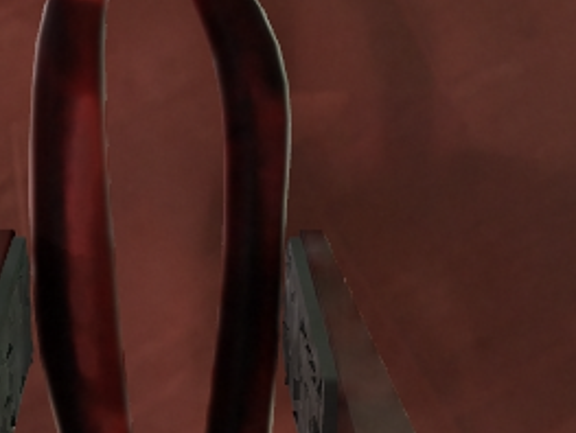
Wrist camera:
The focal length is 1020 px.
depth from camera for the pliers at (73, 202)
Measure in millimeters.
about 173mm
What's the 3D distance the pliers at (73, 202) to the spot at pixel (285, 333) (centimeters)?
about 4.3cm
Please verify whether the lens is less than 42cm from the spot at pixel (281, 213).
yes
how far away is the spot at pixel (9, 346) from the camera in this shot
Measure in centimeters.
about 15.5cm
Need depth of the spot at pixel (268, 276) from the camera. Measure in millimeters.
about 178mm
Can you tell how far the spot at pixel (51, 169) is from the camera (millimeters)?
about 173mm
